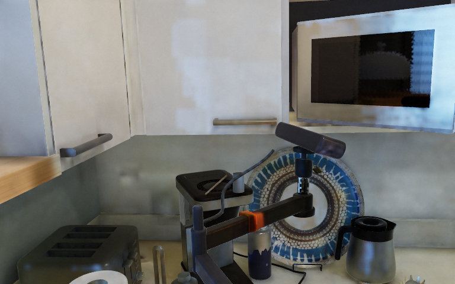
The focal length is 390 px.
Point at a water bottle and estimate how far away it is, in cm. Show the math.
Pixel: (258, 244)
Edges: (247, 252), (271, 252)
Span in the image = 271 - 247 = 24 px
Physical span: about 7.6 cm
Depth = focal length * physical span / span in the image = 390 * 7.6 / 24 = 123.5 cm
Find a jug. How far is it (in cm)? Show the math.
Pixel: (366, 247)
Edges: (334, 249), (394, 249)
Span in the image = 394 - 334 = 60 px
Physical span: about 17.9 cm
Depth = focal length * physical span / span in the image = 390 * 17.9 / 60 = 116.3 cm
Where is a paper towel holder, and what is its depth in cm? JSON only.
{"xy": [162, 274], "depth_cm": 83.2}
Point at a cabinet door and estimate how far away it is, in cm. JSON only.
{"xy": [94, 73], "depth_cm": 88.5}
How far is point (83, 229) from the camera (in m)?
1.23
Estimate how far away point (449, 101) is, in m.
0.81
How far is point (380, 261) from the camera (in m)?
1.19
